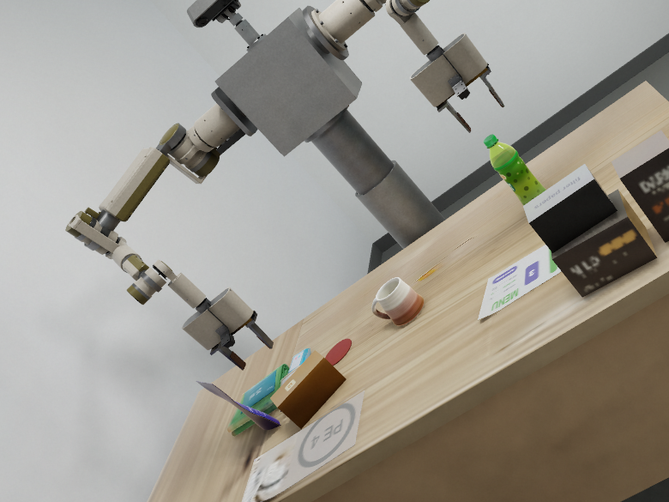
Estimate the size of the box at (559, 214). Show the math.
True size ≈ 13.3 cm
Endpoints: (535, 231), (601, 187)
Size in pixels = √((601 - 535)² + (231 - 187)²) = 79 px
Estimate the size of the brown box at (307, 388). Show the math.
True size ≈ 14.8 cm
Endpoints: (285, 414), (330, 363)
Size in pixels = √((330 - 285)² + (414 - 363)²) = 68 px
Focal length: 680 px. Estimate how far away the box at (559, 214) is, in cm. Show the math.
Distance = focal length · true size / size in pixels = 680 · 13.3 / 79 = 114.5 cm
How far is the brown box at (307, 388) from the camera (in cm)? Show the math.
Distance = focal length · true size / size in pixels = 680 · 14.8 / 68 = 148.0 cm
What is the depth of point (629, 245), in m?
1.150
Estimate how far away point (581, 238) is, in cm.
116.7
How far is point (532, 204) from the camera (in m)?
1.214
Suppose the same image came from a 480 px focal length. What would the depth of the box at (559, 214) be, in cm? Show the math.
Distance = focal length · true size / size in pixels = 480 · 13.3 / 79 = 80.8 cm
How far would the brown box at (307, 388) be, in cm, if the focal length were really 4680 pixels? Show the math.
Distance = focal length · true size / size in pixels = 4680 · 14.8 / 68 = 1018.6 cm
